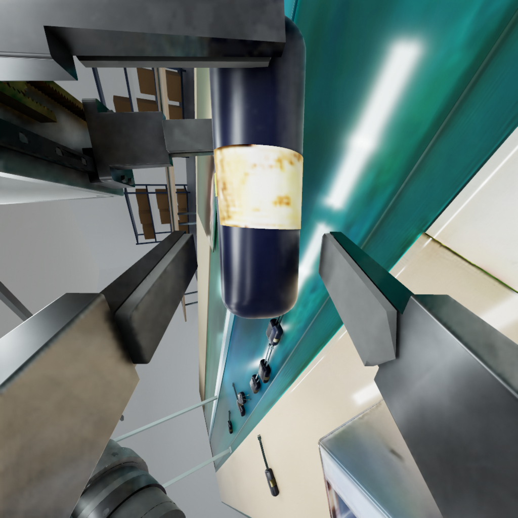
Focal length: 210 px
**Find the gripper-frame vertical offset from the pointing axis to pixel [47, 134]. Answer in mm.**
39 mm up.

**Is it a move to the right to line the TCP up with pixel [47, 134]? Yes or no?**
No.

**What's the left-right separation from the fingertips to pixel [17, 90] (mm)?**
79 mm left.

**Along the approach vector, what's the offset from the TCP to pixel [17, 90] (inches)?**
0.7 in.

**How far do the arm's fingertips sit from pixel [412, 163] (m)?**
0.309 m.

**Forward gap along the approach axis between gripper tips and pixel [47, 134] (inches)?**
1.2 in.

